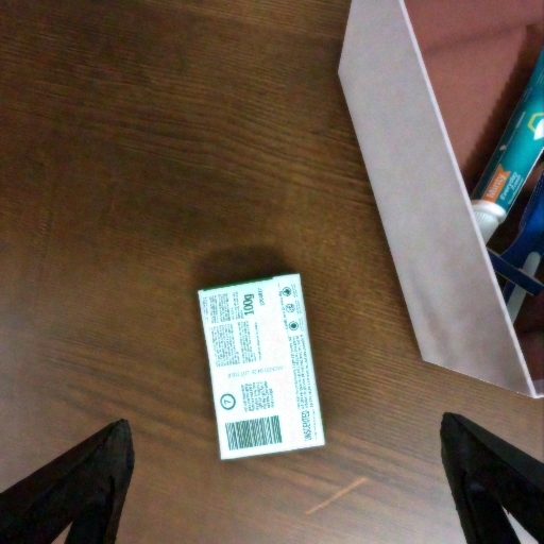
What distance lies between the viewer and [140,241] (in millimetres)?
218

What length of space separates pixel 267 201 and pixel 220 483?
0.542 ft

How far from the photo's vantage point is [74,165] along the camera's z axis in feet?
0.745

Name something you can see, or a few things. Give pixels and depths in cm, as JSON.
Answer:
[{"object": "blue razor", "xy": [514, 257], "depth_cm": 17.9}]

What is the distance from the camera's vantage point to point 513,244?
179 millimetres

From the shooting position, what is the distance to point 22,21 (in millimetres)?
243

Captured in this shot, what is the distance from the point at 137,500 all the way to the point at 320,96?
265mm

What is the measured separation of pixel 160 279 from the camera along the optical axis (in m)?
0.215

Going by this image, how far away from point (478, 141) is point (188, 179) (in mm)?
180

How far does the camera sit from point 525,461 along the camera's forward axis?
66mm

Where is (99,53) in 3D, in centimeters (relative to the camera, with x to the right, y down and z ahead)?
(-11.6, -14.6, 23.7)

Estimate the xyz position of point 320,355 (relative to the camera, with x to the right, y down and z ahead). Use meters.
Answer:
(0.028, 0.048, 0.205)

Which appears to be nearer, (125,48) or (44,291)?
(44,291)

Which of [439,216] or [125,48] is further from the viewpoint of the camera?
[125,48]

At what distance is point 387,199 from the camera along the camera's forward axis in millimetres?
194

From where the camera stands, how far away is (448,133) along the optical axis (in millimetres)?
218

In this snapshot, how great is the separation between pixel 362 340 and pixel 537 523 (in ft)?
0.489

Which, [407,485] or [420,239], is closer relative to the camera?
[420,239]
